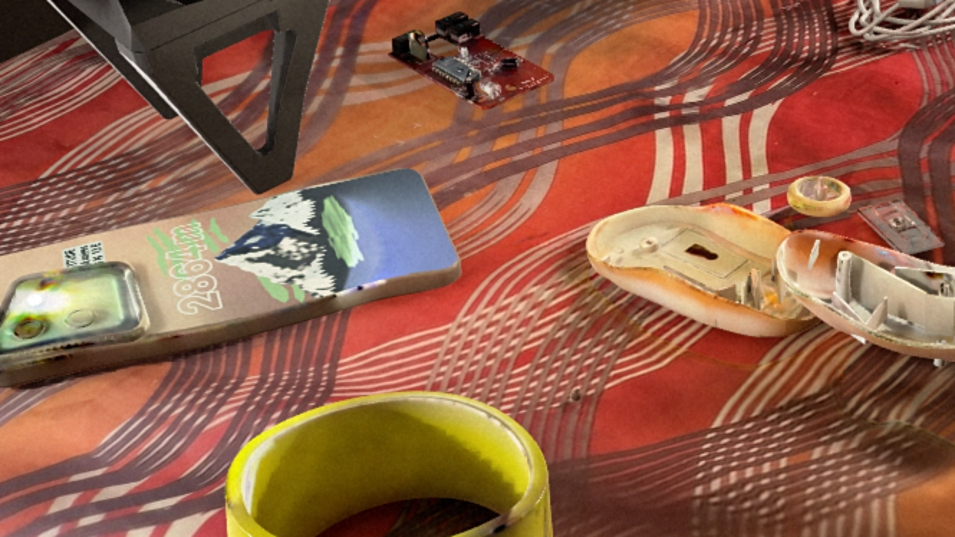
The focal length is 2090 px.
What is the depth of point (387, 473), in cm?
65.0
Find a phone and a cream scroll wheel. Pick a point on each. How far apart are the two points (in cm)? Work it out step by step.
Phone: at (338, 269), depth ≈ 76.1 cm
Cream scroll wheel: at (825, 191), depth ≈ 78.4 cm
Offset in the image plane ≈ 18.2 cm
Depth offset = 78.4 - 76.1 = 2.3 cm
Straight-line distance = sqrt(offset in the image plane^2 + depth offset^2) = sqrt(18.2^2 + 2.3^2) = 18.3 cm
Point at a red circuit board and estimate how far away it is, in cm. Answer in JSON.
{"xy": [473, 66], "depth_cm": 90.0}
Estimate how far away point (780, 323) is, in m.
0.721
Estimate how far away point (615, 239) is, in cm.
78.2
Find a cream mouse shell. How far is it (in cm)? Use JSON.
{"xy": [695, 251], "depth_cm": 77.1}
